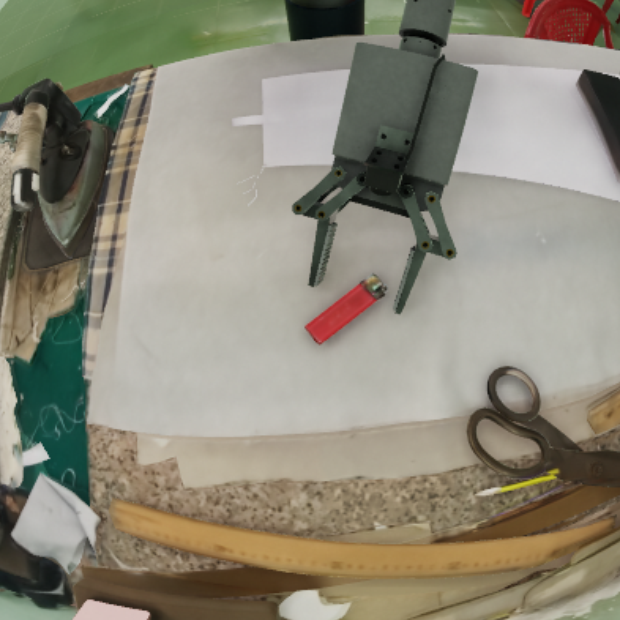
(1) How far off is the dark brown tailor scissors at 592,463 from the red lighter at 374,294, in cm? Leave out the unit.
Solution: 26.9
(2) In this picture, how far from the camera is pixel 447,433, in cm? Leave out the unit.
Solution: 33.0
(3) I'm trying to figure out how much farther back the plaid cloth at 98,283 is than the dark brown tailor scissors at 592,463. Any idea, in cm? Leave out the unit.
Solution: 10.8
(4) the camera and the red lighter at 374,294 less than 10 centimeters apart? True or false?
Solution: false
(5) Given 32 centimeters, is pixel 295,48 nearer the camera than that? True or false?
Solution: false
